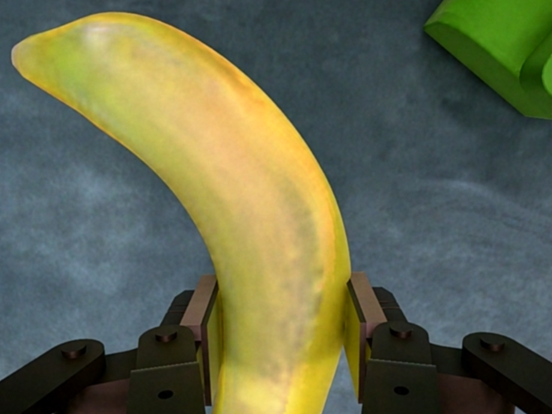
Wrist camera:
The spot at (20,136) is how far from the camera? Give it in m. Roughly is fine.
0.23

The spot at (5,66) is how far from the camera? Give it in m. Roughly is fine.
0.23

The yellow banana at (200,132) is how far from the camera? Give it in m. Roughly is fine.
0.12

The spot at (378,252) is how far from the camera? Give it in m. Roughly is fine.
0.24

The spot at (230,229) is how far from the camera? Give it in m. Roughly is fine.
0.13

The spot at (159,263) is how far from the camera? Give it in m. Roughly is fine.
0.25

